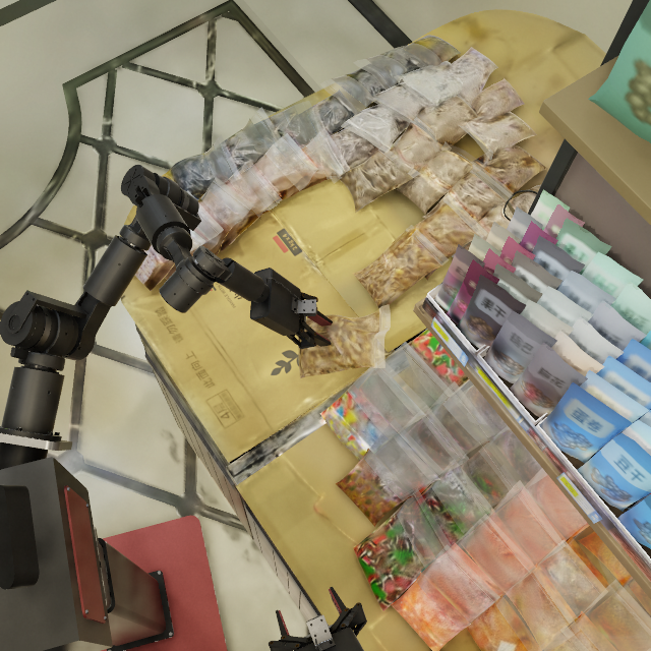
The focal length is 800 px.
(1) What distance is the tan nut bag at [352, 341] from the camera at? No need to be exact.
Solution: ~157 centimetres
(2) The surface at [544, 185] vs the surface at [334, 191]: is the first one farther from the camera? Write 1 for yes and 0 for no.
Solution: 0
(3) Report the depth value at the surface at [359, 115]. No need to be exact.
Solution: ~201 centimetres
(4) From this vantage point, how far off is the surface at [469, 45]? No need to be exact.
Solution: ~224 centimetres
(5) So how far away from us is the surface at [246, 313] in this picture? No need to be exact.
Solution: ~189 centimetres
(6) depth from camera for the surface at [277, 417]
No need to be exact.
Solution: ~179 centimetres
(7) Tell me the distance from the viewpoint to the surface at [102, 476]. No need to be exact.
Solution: ~256 centimetres
